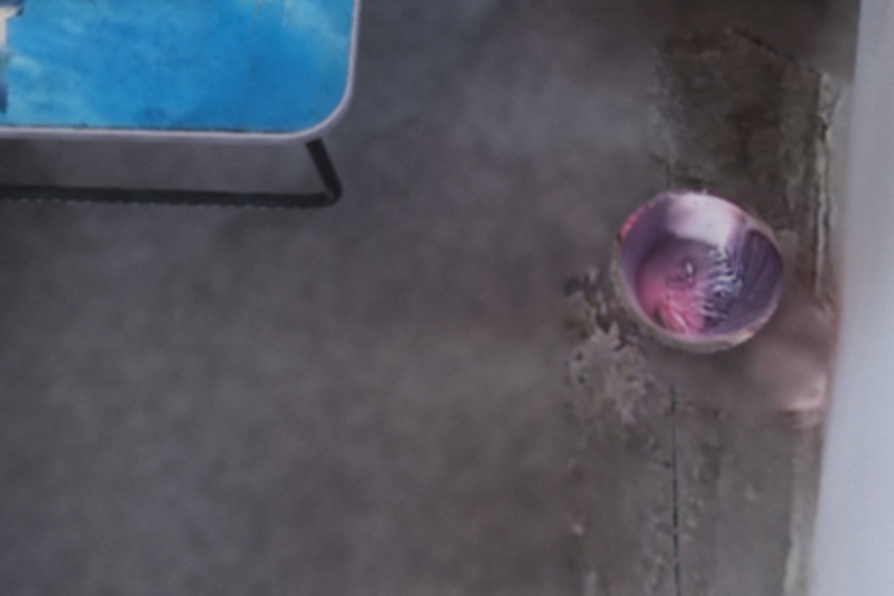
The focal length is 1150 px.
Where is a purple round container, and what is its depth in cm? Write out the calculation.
Location: (666, 263)
Edge pixels: (611, 270), (783, 270)
Size in the image = 783 - 611 = 172 px
Actual size ≈ 18.1 cm
Distance = focal length * actual size / size in the image = 1150 * 18.1 / 172 = 121.0 cm
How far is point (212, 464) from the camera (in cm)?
122.0
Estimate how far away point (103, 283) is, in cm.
128.3
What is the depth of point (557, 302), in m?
1.280
